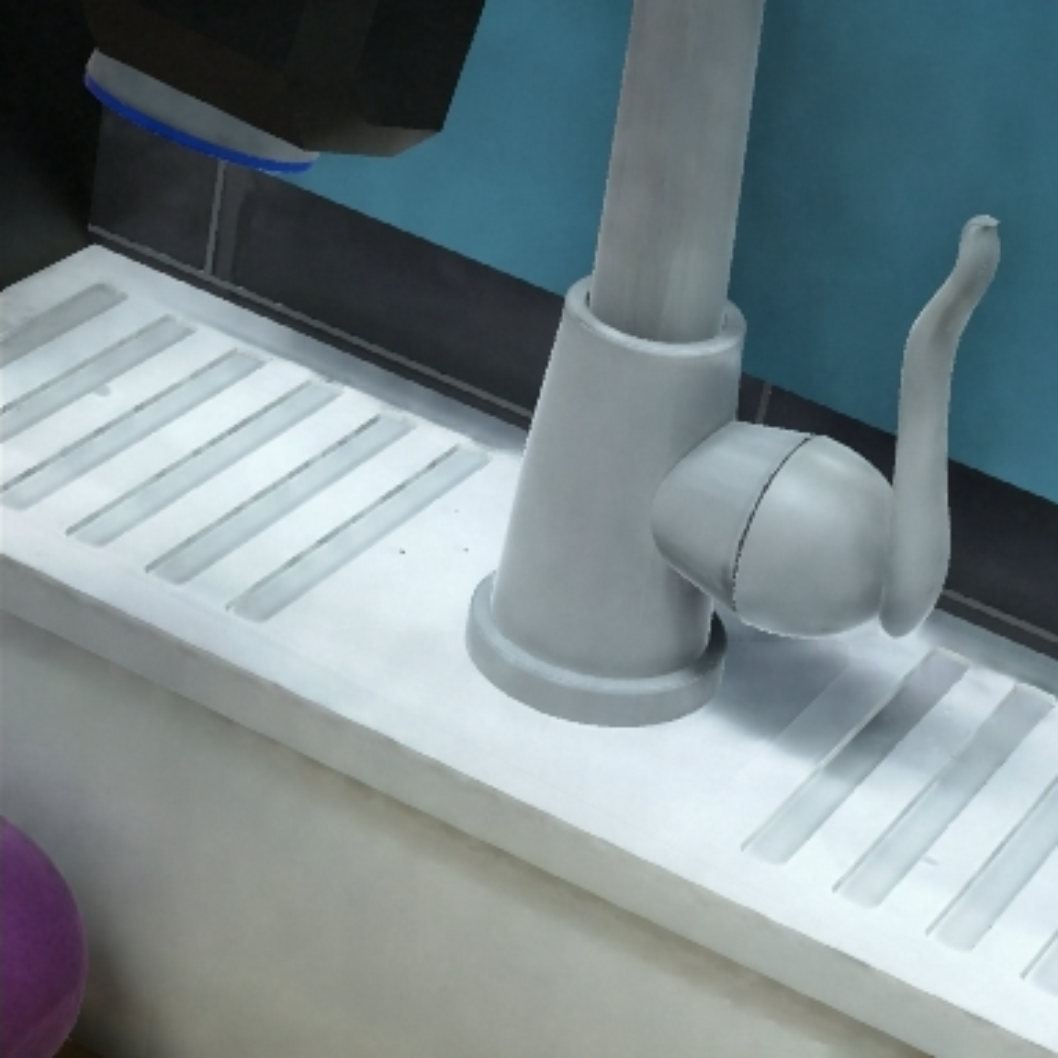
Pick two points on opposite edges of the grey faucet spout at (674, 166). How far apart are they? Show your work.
Physical span ≈ 2.2 cm
Edges: (612, 158), (740, 175)
Span in pixels = √((740 − 612)² + (175 − 158)²) = 129 px
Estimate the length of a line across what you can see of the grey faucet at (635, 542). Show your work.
Physical span ≈ 7.6 cm
Edges: (579, 724), (699, 341)
Span in pixels = √((699 − 579)² + (724 − 341)²) = 401 px
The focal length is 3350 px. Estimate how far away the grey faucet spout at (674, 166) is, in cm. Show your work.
Depth = focal length × physical span / span in pixels = 3350 × 2.2 / 129 = 57.1 cm
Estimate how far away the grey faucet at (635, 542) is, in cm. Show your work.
Depth = focal length × physical span / span in pixels = 3350 × 7.6 / 401 = 63.5 cm
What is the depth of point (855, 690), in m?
0.641
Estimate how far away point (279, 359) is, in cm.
70.9
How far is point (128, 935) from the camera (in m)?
0.653
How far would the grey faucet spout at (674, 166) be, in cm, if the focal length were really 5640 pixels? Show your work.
Depth = focal length × physical span / span in pixels = 5640 × 2.2 / 129 = 96.2 cm
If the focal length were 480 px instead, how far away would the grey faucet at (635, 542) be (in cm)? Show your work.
Depth = focal length × physical span / span in pixels = 480 × 7.6 / 401 = 9.1 cm
